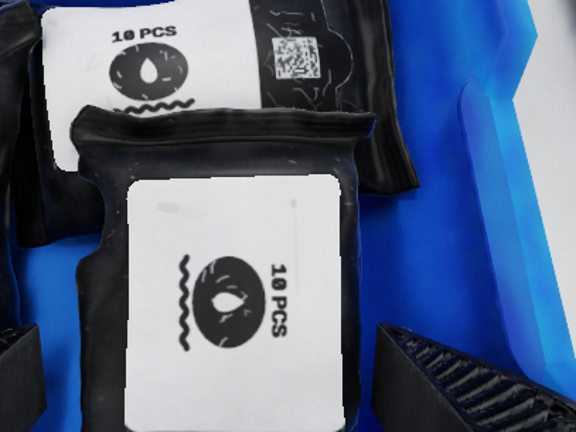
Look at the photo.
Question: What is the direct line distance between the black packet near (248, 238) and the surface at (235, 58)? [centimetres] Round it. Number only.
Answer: 6

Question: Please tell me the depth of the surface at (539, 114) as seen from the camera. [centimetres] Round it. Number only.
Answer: 23

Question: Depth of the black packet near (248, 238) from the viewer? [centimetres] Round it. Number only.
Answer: 10

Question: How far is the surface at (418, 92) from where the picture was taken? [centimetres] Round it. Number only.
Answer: 13

